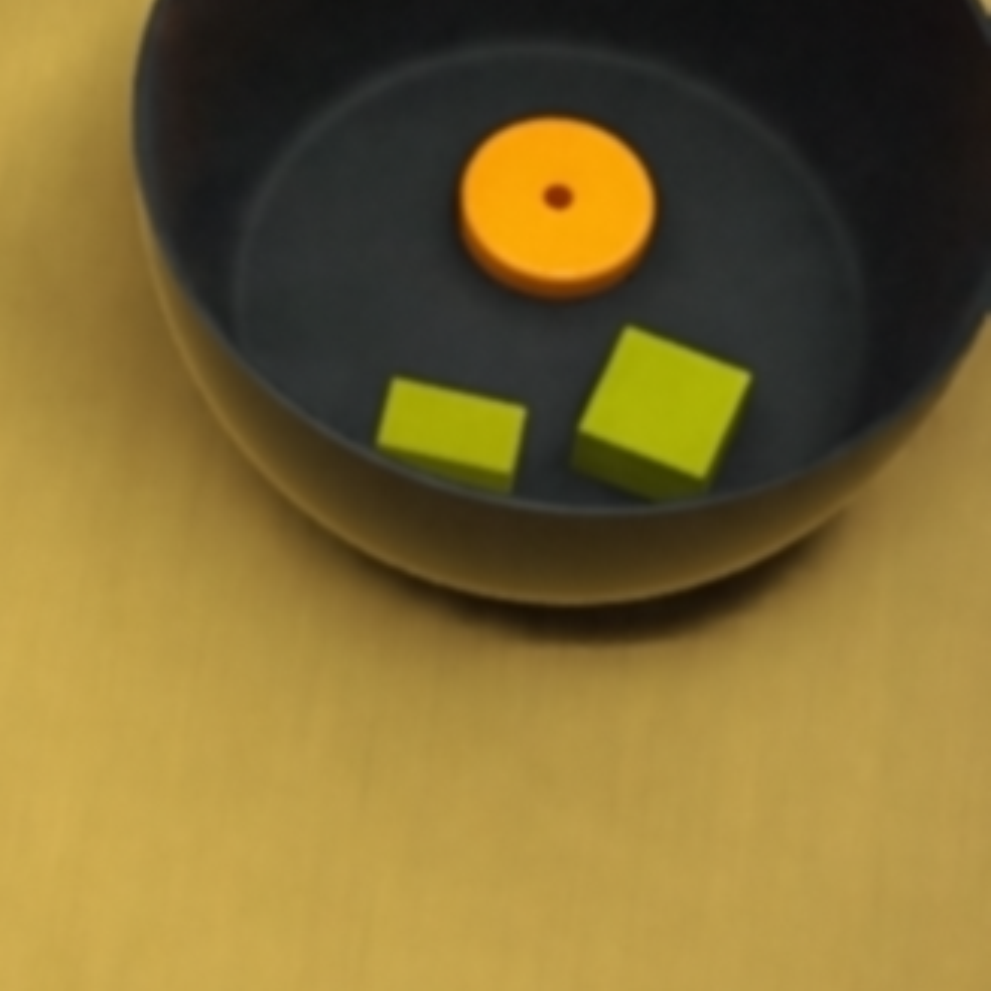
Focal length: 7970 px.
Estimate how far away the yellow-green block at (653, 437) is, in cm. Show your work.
True size ≈ 2.9 cm
Endpoints: (632, 492), (688, 351)
Size in pixels = √((688 - 632)² + (492 - 351)²) = 152 px
Distance = focal length × true size / size in pixels = 7970 × 2.9 / 152 = 152.1 cm
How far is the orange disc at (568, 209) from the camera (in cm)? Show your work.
True size ≈ 3.8 cm
Endpoints: (459, 209), (651, 209)
Size in pixels = 651 - 459 = 192 px
Distance = focal length × true size / size in pixels = 7970 × 3.8 / 192 = 157.7 cm
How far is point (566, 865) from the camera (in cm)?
150.6
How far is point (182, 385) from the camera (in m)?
1.562
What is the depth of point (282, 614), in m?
1.534
